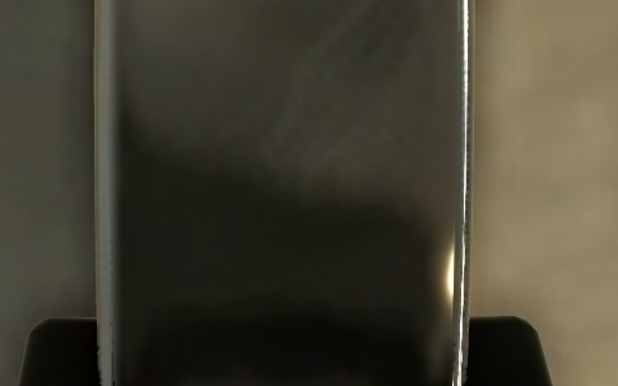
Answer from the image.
Operator: As seen in the photo, which lies farther from the camera: pixel [530, 266] or pixel [385, 130]?
Robot: pixel [530, 266]
Operator: Is pixel [334, 329] out past 5 centimeters from the camera? (yes/no)
Robot: Yes
Operator: Need the farther of pixel [28, 41] and pixel [250, 114] from the camera.
Robot: pixel [28, 41]
Operator: Camera-to-pixel [52, 66] range in centimeters? Leave out the unit.
Robot: 11.1
